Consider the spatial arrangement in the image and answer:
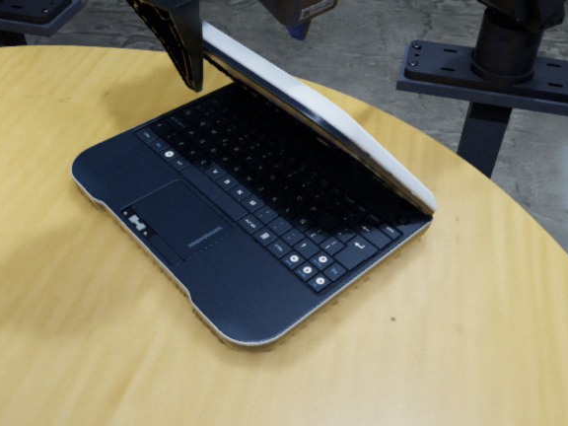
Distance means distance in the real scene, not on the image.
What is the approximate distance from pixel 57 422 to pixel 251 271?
0.537ft

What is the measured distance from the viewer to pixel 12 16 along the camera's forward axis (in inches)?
29.23

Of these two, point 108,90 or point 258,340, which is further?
point 108,90

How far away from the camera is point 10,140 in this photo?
612mm

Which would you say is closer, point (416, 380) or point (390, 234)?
point (416, 380)

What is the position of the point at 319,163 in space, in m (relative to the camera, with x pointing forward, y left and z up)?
(0.554, -0.031, 0.044)

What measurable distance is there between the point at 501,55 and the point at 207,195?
332 millimetres

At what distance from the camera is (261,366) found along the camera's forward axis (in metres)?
0.43

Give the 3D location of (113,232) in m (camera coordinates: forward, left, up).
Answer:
(0.524, 0.142, -0.016)

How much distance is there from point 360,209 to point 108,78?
1.133ft

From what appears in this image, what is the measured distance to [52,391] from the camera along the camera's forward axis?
41.8 cm

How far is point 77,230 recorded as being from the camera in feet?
1.73

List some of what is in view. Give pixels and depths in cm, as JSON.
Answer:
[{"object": "laptop screen", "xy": [250, 76], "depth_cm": 37.4}]

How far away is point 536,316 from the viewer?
46.6 cm

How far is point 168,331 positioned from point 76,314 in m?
0.07

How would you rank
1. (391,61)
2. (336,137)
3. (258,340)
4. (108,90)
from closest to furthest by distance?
(336,137)
(258,340)
(108,90)
(391,61)

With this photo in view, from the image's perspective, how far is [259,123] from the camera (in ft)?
1.95

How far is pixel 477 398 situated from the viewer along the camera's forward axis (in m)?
0.42
